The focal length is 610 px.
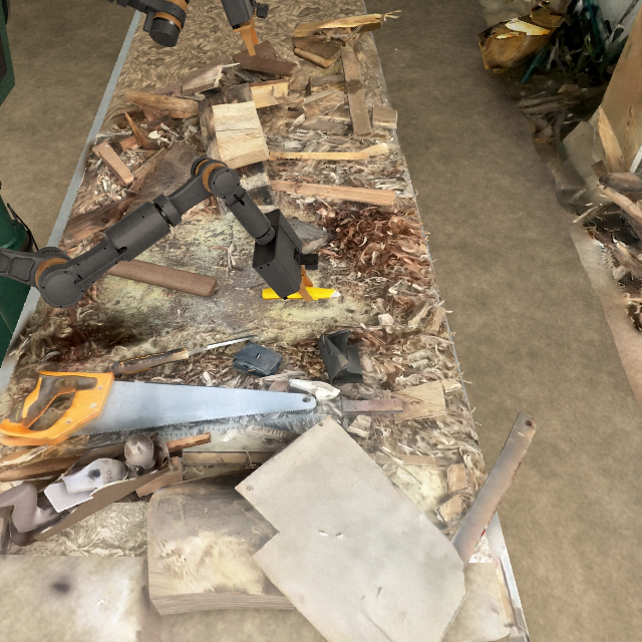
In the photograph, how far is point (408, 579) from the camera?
806 mm

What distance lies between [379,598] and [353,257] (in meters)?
0.705

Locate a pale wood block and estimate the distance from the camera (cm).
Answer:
[250,143], 136.7 cm

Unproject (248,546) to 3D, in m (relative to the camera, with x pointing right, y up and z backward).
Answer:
(-0.096, -0.299, -0.807)

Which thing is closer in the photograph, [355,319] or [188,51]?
[355,319]

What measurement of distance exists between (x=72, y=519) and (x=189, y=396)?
10.29 inches

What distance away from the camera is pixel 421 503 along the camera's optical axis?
0.928m

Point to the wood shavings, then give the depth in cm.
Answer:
(408, 367), 108.9 cm

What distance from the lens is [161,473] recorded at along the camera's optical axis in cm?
90.2

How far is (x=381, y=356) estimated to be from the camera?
3.609 ft

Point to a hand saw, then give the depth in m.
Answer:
[99, 405], 1.005 m

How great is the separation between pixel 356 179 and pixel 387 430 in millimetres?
669

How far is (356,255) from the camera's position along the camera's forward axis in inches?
50.78

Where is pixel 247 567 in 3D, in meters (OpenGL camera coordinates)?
(-0.096, -0.320, -0.791)

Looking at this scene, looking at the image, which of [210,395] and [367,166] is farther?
[367,166]

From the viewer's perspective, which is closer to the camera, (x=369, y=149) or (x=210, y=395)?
(x=210, y=395)

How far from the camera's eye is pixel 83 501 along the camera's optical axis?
33.08 inches

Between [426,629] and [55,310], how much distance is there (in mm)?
870

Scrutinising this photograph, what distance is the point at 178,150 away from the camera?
142.8 cm

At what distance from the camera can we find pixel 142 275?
123.8 cm

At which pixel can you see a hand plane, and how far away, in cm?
[74, 493], 84.3 cm
